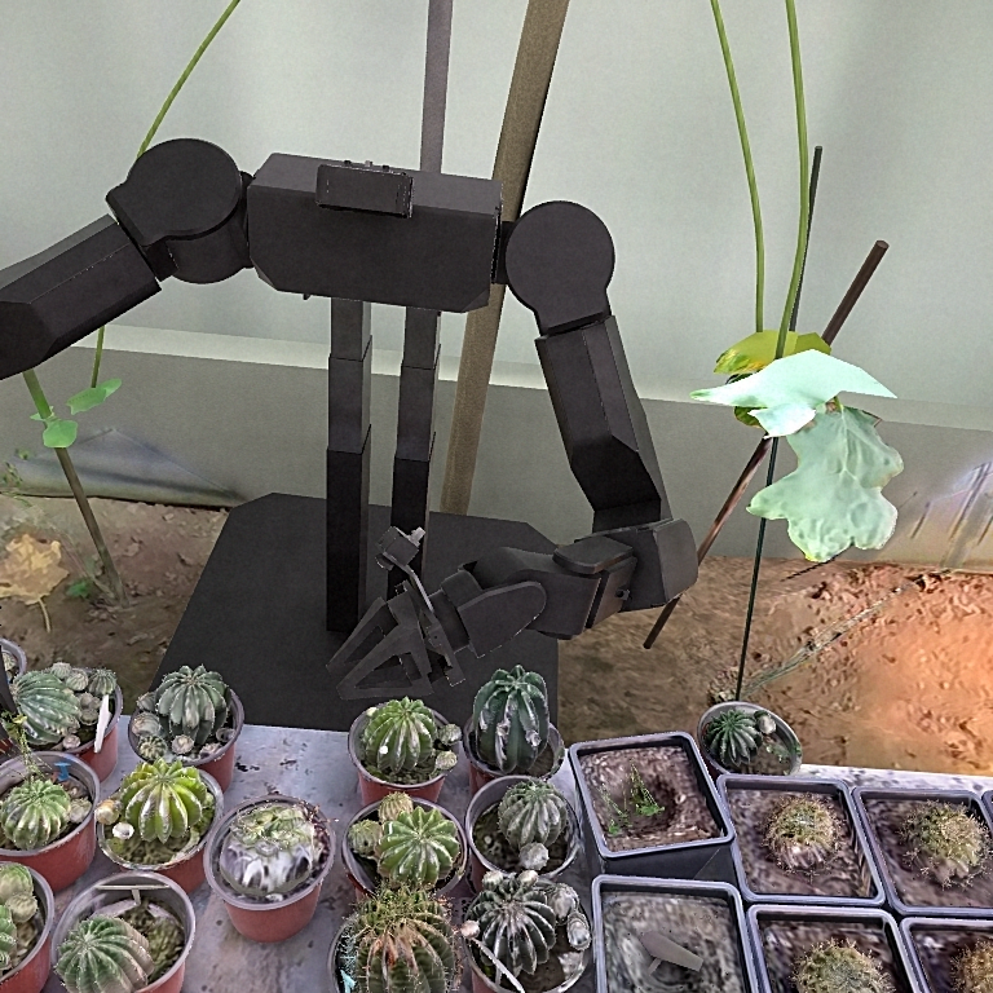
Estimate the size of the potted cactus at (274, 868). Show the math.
True size ≈ 11.7 cm
Endpoints: (207, 843), (320, 886)
Size in pixels = sqrt((320 - 207)^2 + (886 - 843)^2) = 121 px
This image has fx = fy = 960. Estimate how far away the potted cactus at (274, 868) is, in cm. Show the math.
Distance = focal length * true size / size in pixels = 960 * 11.7 / 121 = 92.8 cm
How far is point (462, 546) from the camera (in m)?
1.743
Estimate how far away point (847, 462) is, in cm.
108.4
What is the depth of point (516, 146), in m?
1.537
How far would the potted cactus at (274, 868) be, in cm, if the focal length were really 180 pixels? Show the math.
Distance = focal length * true size / size in pixels = 180 * 11.7 / 121 = 17.4 cm
